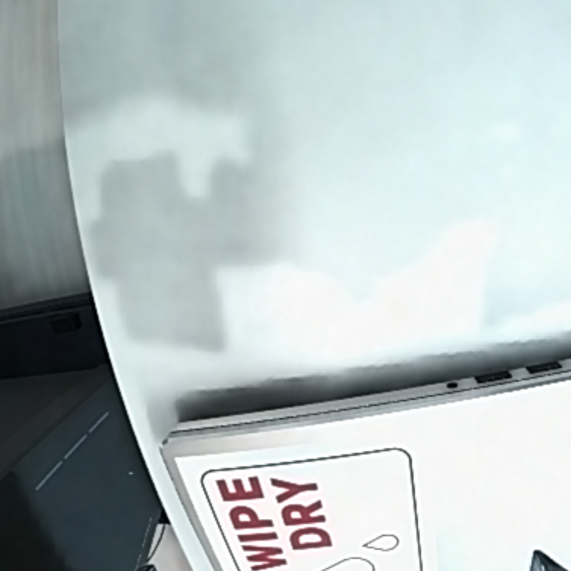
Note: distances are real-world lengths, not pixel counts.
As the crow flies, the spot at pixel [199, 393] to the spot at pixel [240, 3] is 13.8 centimetres.
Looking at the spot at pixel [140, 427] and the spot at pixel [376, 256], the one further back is the spot at pixel [140, 427].
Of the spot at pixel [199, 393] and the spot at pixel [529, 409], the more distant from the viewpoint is the spot at pixel [199, 393].
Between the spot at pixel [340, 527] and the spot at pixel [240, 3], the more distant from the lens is the spot at pixel [340, 527].
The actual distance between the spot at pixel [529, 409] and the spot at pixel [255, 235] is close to 11.1 centimetres.
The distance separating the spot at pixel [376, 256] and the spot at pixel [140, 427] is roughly 11.5 centimetres.
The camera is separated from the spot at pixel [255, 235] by 15.8 centimetres.
